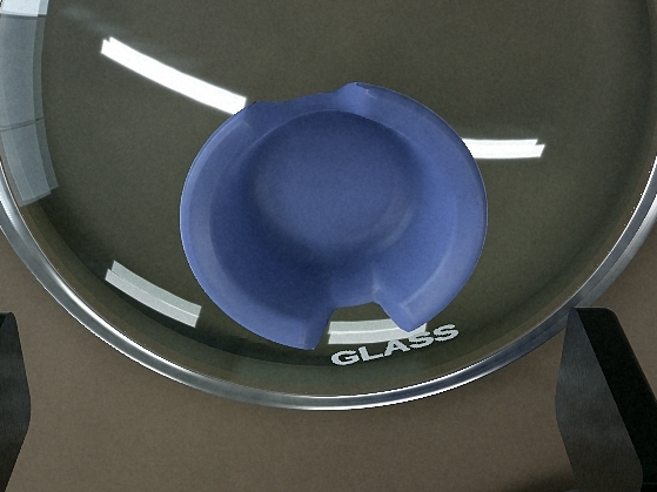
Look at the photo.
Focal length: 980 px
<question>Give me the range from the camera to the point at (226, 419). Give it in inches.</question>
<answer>11.6 in</answer>
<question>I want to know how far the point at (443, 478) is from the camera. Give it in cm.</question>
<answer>30.9 cm</answer>
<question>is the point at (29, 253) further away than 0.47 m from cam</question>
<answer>no</answer>
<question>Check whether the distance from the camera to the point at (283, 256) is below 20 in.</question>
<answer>yes</answer>
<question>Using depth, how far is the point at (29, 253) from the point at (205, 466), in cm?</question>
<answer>9.5 cm</answer>
